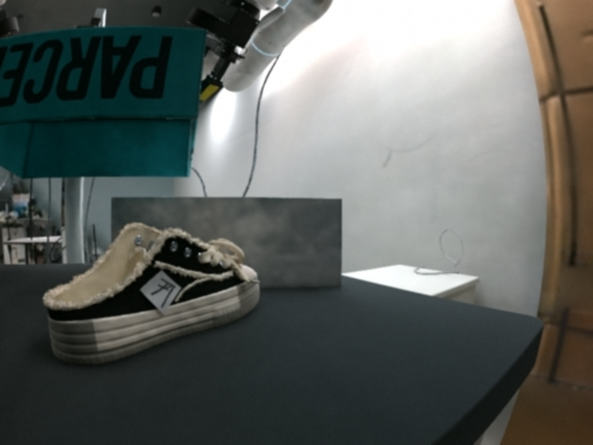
<question>Depth check: is the surface at (314, 378) in front of the teal shoebox seen at (154, 84) from the camera's point of view? (Y/N)</question>
<answer>Y</answer>
<question>how much behind the surface at (309, 416) is the surface at (15, 78)
No need to be exact. Reply in plain English.</question>
<answer>Approximately 0.11 m.</answer>
<question>Camera distance of the surface at (393, 317)? No need to be exact. Reply in plain English.</question>
<answer>Roughly 0.33 m.</answer>
<question>Depth comparison between the surface at (154, 256) and the surface at (451, 364): which is farther? Reply in plain English.</question>
<answer>That would be the surface at (154, 256).</answer>
